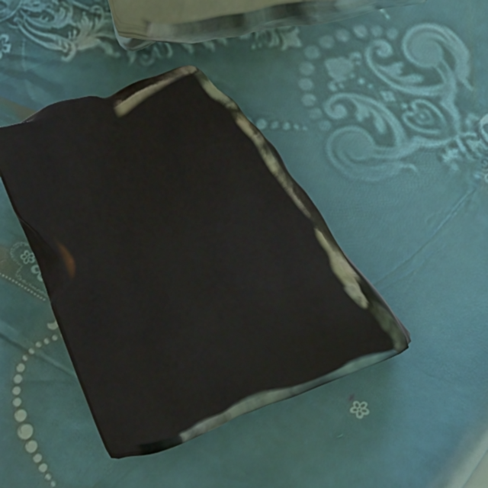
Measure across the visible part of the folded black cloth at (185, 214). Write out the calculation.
True size ~ 34.2 cm
Opposite edges: (131, 83), (264, 406)
Size in the image = sqrt((264 - 131)**2 + (406 - 83)**2) = 349 px
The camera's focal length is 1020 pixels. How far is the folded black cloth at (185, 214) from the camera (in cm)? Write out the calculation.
Depth = focal length * true size / size in the image = 1020 * 34.2 / 349 = 100.0 cm
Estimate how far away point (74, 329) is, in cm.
96.1
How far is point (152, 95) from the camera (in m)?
1.006
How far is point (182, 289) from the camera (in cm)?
98.2
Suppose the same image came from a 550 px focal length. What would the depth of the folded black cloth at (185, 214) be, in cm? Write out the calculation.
Depth = focal length * true size / size in the image = 550 * 34.2 / 349 = 53.9 cm
